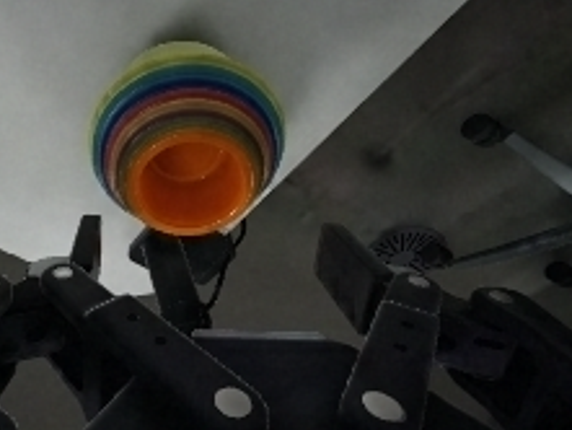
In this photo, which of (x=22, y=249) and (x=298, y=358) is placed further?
(x=22, y=249)

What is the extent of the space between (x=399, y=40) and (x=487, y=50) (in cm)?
83.6

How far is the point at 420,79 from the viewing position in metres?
0.982

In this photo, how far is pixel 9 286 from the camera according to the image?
95 mm

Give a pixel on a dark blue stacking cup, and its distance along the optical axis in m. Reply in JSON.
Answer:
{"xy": [117, 117], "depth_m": 0.160}

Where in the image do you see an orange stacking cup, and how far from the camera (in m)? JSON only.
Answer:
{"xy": [208, 180], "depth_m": 0.200}

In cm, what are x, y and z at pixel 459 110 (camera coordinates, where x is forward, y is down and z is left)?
(105.6, -21.8, -32.0)

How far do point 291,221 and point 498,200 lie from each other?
1.563 ft

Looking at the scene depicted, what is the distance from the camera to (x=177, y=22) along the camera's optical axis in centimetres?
19.5

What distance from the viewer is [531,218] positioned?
1.328 metres

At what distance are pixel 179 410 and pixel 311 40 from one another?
189 mm

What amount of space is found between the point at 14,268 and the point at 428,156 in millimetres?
1029

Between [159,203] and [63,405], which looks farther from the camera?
[63,405]

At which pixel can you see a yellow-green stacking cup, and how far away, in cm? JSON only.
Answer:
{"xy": [159, 63], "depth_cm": 16.0}

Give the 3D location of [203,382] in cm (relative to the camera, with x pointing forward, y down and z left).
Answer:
(7.7, 2.9, 1.5)

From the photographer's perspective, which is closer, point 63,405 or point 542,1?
point 542,1

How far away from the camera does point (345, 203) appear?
1.150 m

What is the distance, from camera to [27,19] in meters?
0.172

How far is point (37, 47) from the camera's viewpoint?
0.595ft

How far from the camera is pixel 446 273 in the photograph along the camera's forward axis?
1403 millimetres
